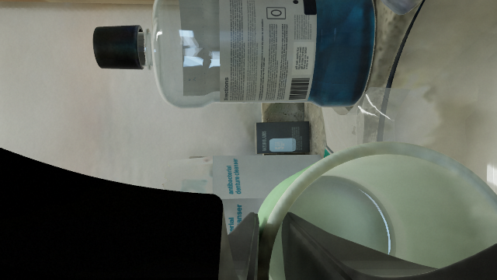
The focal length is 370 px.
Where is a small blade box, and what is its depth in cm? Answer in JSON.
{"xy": [279, 140], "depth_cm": 58.9}
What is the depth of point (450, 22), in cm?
33.4
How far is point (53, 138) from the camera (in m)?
0.612
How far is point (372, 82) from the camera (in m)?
0.361
